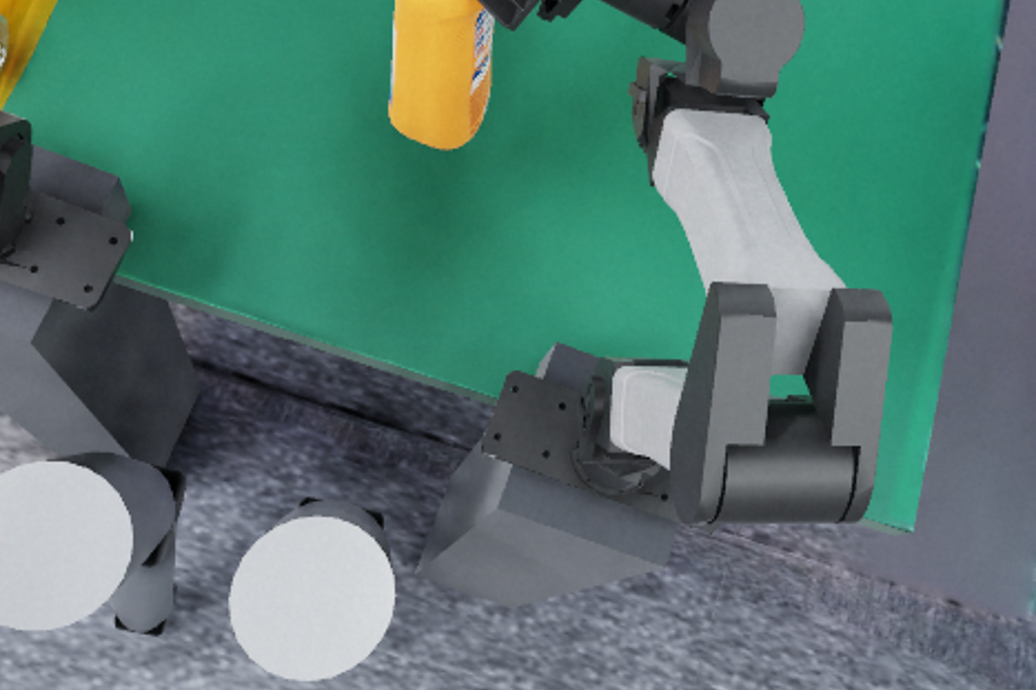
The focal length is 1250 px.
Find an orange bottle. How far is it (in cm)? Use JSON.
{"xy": [458, 58], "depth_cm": 85.1}
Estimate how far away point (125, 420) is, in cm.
131.5
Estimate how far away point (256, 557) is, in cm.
95.7
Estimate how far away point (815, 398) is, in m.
0.637
